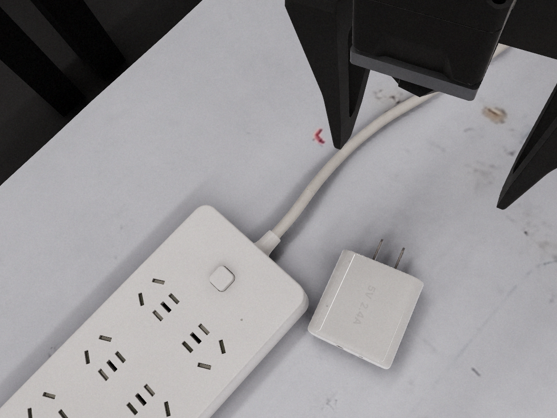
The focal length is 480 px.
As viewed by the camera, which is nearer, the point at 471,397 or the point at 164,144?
the point at 471,397

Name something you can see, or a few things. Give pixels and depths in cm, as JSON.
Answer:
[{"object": "white power strip", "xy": [164, 348], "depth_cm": 26.7}, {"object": "white usb wall charger", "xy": [366, 292], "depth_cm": 25.7}]

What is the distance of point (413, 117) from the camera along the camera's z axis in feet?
1.048

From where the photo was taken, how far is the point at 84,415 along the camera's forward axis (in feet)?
0.856

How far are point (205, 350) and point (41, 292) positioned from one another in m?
0.129

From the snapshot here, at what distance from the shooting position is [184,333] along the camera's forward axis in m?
0.268

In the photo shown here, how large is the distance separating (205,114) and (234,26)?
0.249 feet

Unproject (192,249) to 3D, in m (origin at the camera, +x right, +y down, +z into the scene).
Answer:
(-0.050, 0.024, 0.284)

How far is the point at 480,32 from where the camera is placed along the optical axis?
0.075m

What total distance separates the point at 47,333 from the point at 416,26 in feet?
0.995

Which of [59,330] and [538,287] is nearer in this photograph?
[538,287]

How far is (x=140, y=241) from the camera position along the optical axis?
0.320m

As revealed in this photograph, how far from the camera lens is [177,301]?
0.907 feet

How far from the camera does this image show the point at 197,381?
25.8cm

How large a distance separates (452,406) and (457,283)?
6.8 cm

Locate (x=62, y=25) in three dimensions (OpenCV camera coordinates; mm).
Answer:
(-315, -268, 725)

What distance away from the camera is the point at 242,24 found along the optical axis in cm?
36.8

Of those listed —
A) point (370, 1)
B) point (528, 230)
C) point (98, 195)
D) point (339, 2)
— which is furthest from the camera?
point (98, 195)
